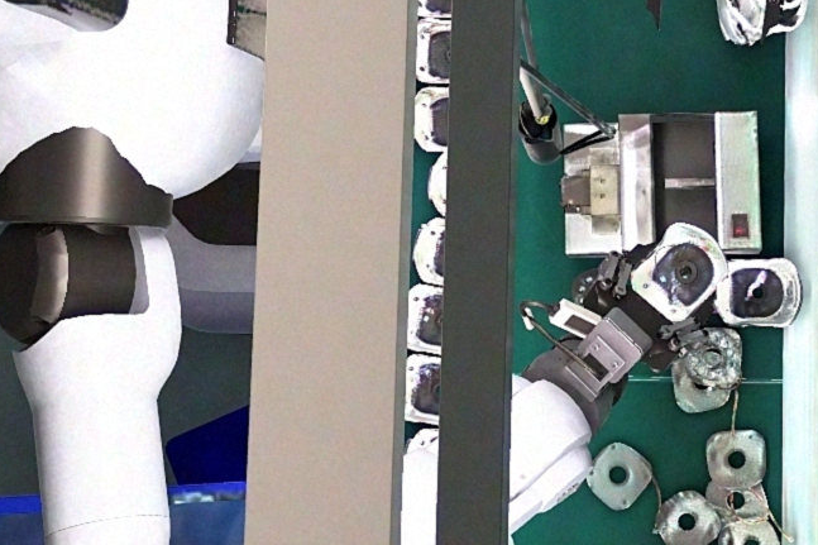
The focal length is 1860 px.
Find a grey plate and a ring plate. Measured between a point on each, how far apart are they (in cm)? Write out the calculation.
Grey plate: at (683, 397), depth: about 185.5 cm
Ring plate: at (666, 525), depth: about 183.9 cm
Difference in the image plane: about 12.5 cm
Depth difference = 185.5 - 183.9 = 1.6 cm
Distance = sqrt(difference in the image plane^2 + depth difference^2) = sqrt(12.5^2 + 1.6^2) = 12.6 cm
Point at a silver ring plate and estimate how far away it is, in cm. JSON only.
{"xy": [693, 367], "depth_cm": 185.4}
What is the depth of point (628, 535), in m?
1.85
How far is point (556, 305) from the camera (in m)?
1.43
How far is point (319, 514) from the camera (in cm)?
87.2
